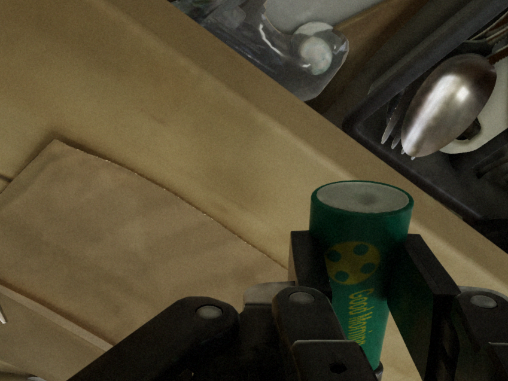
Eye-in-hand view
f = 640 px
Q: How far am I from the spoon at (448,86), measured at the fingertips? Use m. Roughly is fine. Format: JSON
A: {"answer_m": 0.29}
